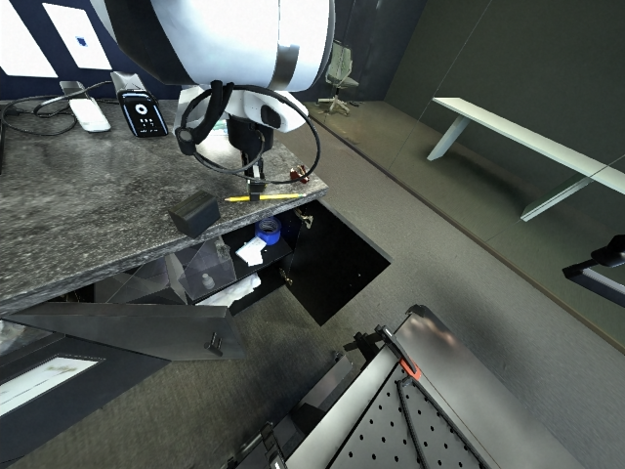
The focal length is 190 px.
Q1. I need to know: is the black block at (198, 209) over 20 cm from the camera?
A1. Yes

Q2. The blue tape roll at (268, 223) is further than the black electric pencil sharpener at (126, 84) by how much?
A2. About 39.3 cm

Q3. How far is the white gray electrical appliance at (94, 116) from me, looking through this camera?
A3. About 44.7 cm

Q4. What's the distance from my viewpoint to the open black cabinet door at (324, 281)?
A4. About 75.6 cm

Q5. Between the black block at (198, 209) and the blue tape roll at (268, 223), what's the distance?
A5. About 51.8 cm

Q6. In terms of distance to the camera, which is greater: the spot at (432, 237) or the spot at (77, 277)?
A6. The spot at (432, 237)

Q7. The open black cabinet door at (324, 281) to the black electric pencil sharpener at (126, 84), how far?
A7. About 81.0 cm

